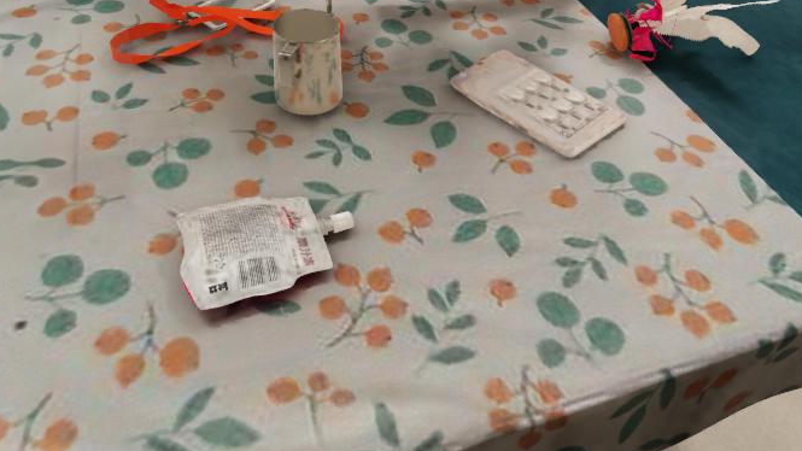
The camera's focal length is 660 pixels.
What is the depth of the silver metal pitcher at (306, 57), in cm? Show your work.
Actual size ≈ 10.6 cm
Edge pixels: (306, 8), (306, 114)
Size in pixels = 114 - 8 = 106 px
Distance = focal length · actual size / size in pixels = 660 · 10.6 / 106 = 66.0 cm
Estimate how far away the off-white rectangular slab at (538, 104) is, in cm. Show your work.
Actual size ≈ 16.6 cm
Edge pixels: (470, 66), (600, 138)
Size in pixels = √((600 - 470)² + (138 - 66)²) = 149 px
Distance = focal length · actual size / size in pixels = 660 · 16.6 / 149 = 73.5 cm
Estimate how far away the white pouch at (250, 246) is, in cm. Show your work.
Actual size ≈ 12.3 cm
Edge pixels: (181, 264), (334, 226)
Size in pixels = √((334 - 181)² + (264 - 226)²) = 158 px
Distance = focal length · actual size / size in pixels = 660 · 12.3 / 158 = 51.4 cm
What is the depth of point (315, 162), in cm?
62.1
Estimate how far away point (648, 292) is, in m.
0.535
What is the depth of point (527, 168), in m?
0.637
